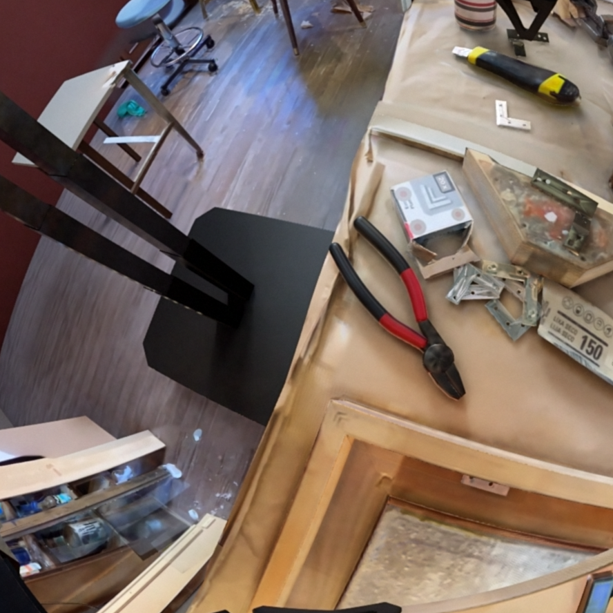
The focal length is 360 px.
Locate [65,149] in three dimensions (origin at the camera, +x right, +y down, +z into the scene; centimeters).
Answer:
(-37.3, -23.8, 43.7)

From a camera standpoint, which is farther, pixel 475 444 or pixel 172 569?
pixel 172 569

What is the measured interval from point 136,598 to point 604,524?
112.8 centimetres

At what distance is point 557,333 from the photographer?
0.829 feet

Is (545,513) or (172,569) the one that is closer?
(545,513)

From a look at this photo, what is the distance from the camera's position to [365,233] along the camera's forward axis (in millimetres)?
314

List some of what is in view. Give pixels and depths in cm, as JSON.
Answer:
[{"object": "printed beige paper strip", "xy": [576, 329], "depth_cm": 24.8}, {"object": "mottled triangular box", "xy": [531, 225], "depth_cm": 24.7}]

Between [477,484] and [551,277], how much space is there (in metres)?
0.181

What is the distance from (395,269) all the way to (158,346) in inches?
40.98

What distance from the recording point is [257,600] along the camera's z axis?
0.201 m

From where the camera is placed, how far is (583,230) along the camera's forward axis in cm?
22.3

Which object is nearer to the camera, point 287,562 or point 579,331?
point 287,562

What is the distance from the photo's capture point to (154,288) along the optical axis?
2.374 feet

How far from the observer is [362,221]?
316 millimetres

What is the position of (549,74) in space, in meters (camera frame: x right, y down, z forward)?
(0.280, -0.267, 0.293)

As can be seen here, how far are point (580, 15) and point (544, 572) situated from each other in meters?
0.678

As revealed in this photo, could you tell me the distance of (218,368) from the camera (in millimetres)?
1067

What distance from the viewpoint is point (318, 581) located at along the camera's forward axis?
0.781ft
